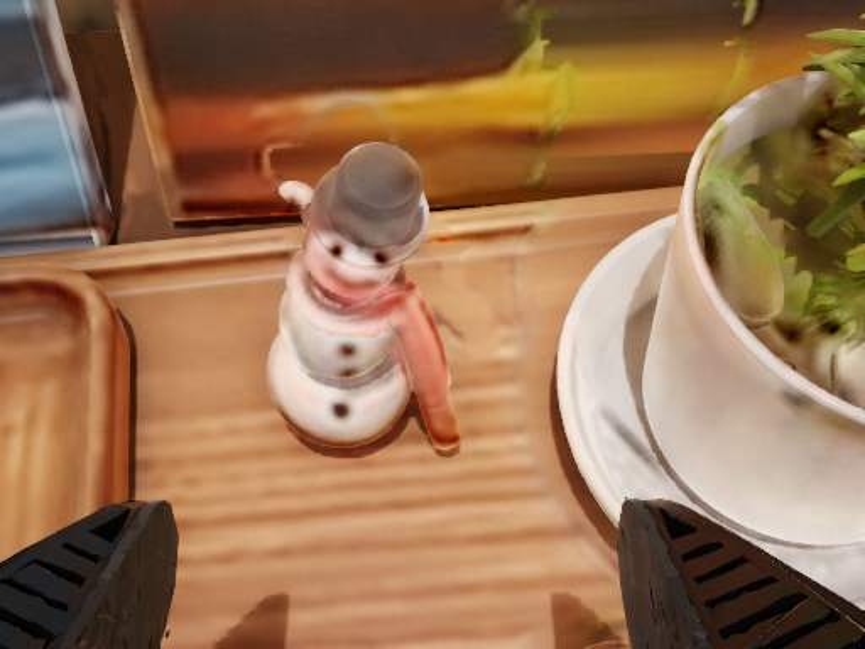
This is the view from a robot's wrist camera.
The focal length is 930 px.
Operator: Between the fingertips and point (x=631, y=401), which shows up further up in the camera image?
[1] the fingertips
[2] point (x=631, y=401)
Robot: [2]
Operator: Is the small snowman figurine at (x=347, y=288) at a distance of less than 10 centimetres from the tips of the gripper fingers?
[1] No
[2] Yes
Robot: [2]
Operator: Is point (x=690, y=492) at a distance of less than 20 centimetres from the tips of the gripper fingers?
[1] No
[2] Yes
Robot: [2]
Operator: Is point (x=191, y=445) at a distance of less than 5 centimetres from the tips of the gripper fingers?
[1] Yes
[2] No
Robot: [2]
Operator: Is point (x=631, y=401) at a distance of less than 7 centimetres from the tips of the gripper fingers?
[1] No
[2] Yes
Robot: [1]
